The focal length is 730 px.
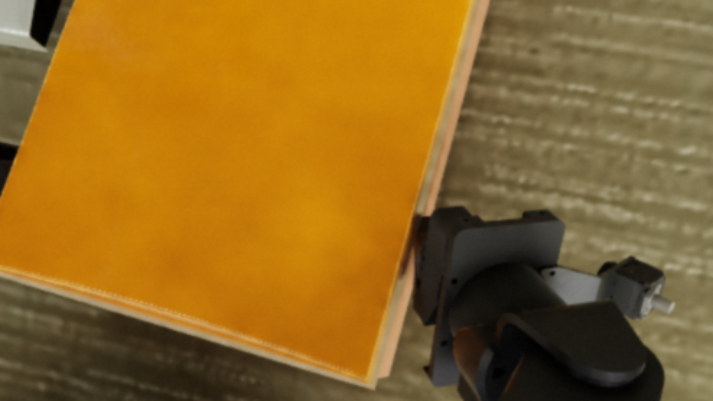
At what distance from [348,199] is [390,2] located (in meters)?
0.124

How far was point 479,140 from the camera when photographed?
58.5 centimetres

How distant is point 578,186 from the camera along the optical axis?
56.6cm

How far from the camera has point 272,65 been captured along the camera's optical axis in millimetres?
444

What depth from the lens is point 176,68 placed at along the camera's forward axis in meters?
0.454

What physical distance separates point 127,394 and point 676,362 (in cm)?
41.7

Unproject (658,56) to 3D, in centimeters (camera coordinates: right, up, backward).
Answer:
(24.1, 11.4, -58.0)

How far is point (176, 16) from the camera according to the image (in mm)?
461

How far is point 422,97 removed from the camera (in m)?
0.428

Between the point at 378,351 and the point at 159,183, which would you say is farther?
the point at 159,183

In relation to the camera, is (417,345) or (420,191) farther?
(417,345)

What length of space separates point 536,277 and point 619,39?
0.969 feet

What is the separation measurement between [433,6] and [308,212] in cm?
14.5

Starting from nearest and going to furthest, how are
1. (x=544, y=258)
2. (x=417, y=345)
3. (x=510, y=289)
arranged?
(x=510, y=289)
(x=544, y=258)
(x=417, y=345)

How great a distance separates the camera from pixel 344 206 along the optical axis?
42.1 centimetres

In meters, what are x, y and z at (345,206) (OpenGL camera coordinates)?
(-0.006, -0.004, -0.421)

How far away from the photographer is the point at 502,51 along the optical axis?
1.964 feet
